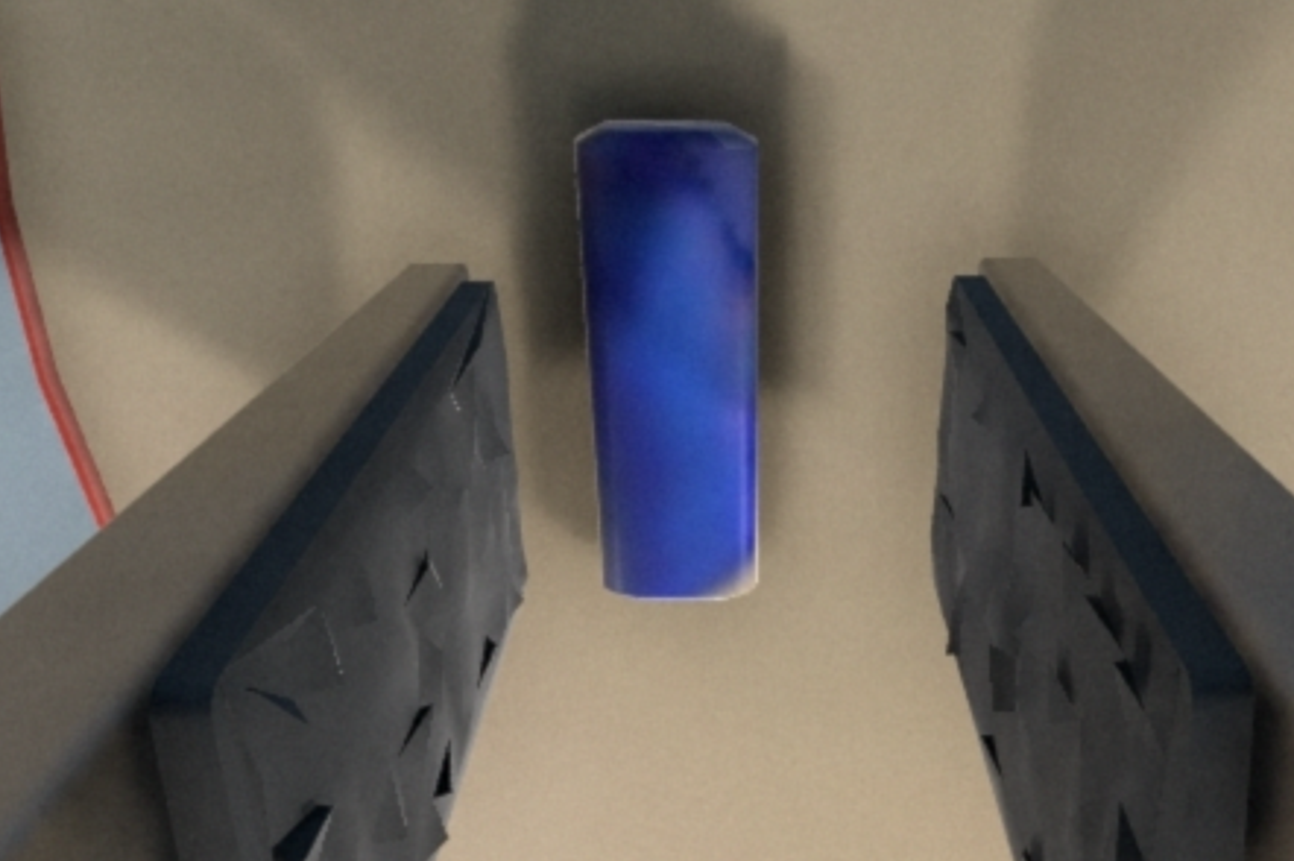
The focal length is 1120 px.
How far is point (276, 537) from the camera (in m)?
0.043
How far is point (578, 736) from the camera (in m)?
0.104
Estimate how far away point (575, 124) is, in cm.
8.2
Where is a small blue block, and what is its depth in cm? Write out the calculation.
Pixel: (657, 411)
Edges: (666, 120), (666, 599)
Apparent span = 599 - 120 = 479 px
Real span ≈ 3.8 cm
Distance from the camera = focal length · real span / apparent span = 1120 · 3.8 / 479 = 8.9 cm
